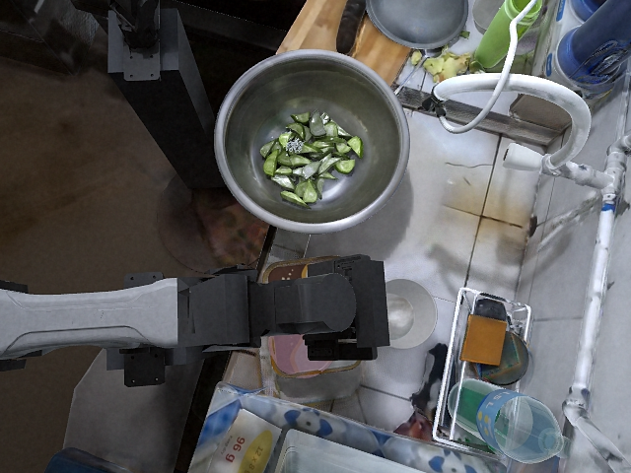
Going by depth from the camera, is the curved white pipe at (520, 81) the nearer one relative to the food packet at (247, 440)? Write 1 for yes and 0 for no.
1
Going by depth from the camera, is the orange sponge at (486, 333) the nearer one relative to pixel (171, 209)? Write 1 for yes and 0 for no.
1
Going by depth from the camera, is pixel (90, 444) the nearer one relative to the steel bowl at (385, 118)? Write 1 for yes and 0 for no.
0
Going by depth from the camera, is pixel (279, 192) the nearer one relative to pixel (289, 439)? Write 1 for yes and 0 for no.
0
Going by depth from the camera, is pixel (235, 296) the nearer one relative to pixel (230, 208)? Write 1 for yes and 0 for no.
1
